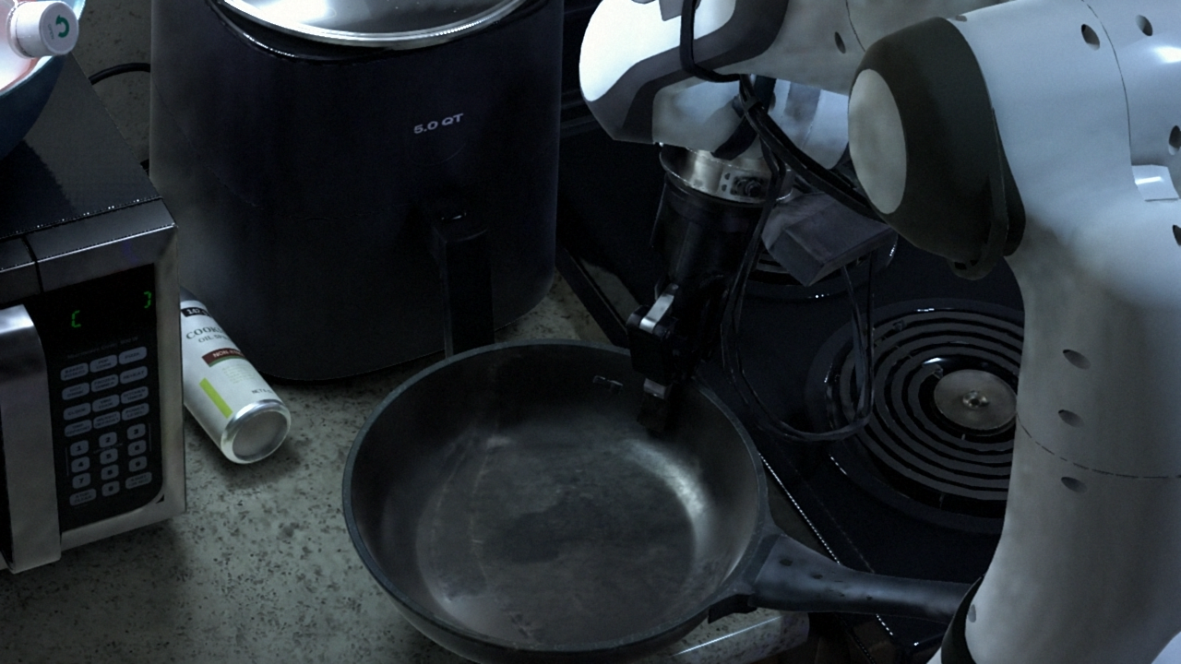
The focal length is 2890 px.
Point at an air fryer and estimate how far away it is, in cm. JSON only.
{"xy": [333, 276], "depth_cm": 198.0}
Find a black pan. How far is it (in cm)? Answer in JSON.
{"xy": [506, 449], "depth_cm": 193.1}
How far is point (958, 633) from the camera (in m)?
1.415
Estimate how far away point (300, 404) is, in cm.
203.7
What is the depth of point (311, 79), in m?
1.869
